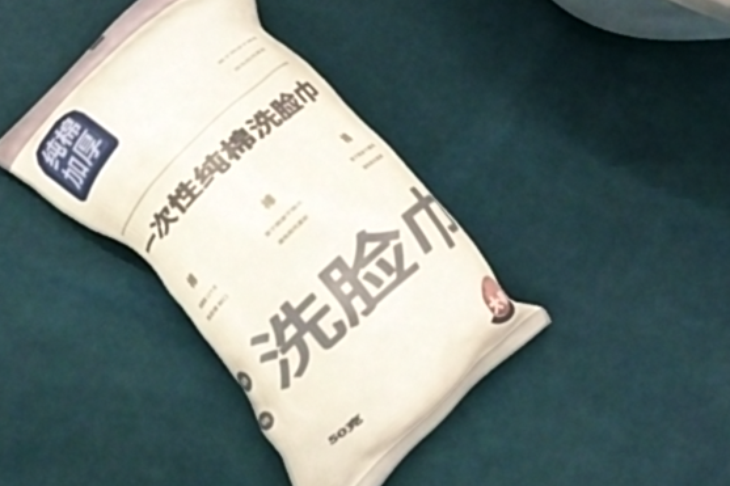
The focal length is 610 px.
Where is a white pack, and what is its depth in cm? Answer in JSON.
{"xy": [425, 317], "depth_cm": 19.7}
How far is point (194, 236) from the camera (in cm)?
19.6
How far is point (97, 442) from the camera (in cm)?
22.3
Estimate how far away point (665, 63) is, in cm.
25.1
